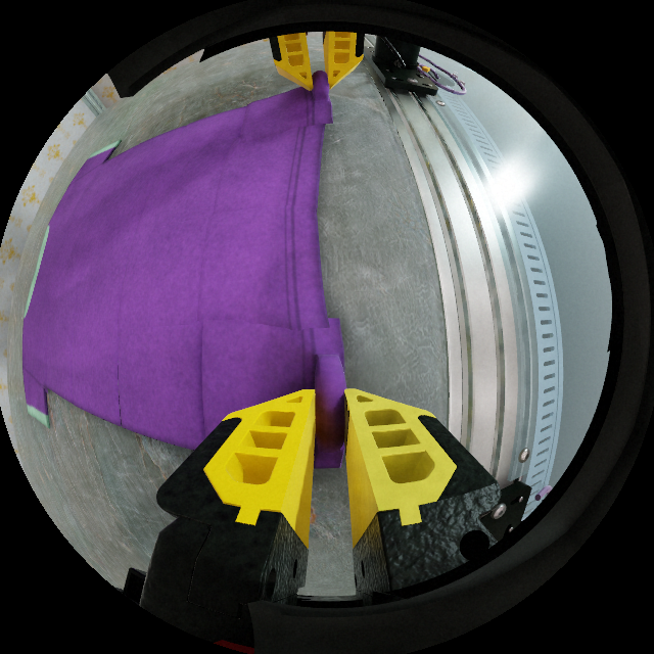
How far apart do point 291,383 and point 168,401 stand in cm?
8.2

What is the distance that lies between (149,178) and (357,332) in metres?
0.228

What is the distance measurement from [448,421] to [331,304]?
0.331 feet

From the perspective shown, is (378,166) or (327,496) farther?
(378,166)

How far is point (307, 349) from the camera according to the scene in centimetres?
10.6

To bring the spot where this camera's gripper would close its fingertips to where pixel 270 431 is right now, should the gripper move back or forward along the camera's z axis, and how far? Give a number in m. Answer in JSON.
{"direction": "back", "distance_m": 0.037}

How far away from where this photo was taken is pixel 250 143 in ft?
0.437

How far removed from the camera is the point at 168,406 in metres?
0.112

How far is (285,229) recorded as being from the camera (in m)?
0.126

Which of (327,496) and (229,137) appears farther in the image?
(229,137)

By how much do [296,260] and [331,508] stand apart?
148mm

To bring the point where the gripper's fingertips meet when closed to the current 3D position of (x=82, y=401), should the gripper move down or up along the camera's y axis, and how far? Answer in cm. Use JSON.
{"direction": "down", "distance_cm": 3.3}

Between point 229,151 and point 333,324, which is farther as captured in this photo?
point 229,151

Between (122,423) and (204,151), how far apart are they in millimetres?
225

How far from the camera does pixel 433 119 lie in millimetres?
156

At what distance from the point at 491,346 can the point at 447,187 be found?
124 millimetres

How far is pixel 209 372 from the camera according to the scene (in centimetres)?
11.2

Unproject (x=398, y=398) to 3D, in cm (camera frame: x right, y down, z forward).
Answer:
(3.9, 3.9, 11.9)

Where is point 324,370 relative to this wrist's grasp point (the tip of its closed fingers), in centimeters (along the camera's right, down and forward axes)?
(-0.2, -1.3, -0.3)

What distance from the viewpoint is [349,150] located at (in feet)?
0.465

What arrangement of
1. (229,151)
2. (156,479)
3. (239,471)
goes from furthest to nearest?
(229,151), (156,479), (239,471)

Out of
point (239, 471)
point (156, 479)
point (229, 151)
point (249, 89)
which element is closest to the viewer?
point (239, 471)

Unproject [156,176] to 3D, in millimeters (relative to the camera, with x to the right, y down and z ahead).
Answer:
(-155, -137, 138)

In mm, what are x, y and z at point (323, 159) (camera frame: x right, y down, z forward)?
(-3, -123, 140)

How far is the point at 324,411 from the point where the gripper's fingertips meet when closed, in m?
0.012

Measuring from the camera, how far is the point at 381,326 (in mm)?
124

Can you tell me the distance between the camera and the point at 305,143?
13.1 cm
